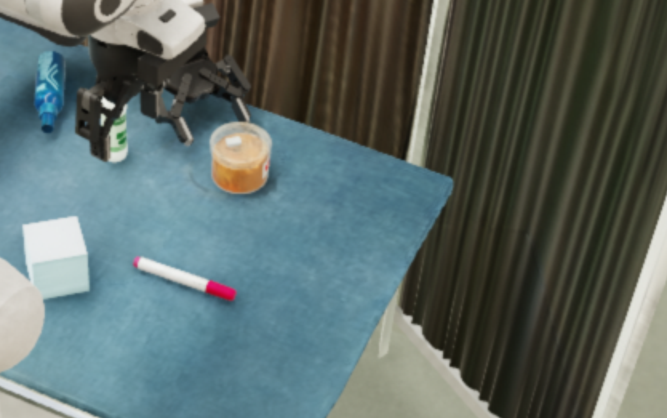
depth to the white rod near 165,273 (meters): 1.92
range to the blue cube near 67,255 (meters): 1.85
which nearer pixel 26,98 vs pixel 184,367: pixel 184,367
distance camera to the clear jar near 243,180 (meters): 2.03
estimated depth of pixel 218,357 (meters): 1.85
